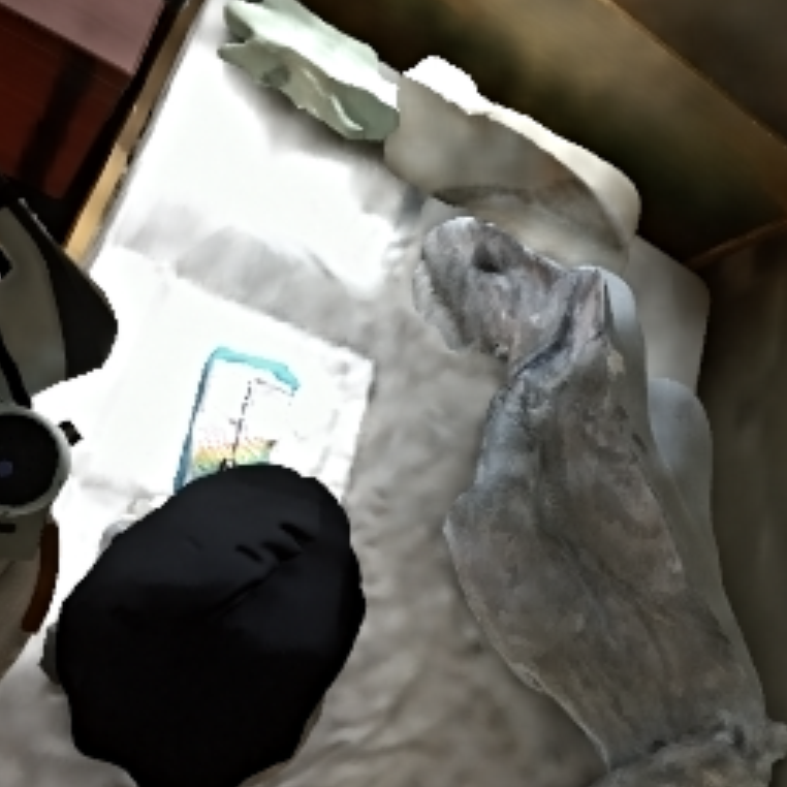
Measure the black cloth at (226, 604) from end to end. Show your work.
True span ~ 55.5 cm
Endpoints: (118, 768), (312, 477)
Span in the image = sqrt((312 - 118)**2 + (768 - 477)**2) = 350 px
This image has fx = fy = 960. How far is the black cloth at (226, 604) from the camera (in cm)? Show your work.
Distance = focal length * true span / span in the image = 960 * 55.5 / 350 = 152.2 cm
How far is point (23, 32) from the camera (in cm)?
175.3
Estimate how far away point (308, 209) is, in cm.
191.6
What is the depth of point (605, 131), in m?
2.37
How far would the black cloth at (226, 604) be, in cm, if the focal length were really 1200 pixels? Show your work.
Distance = focal length * true span / span in the image = 1200 * 55.5 / 350 = 190.3 cm
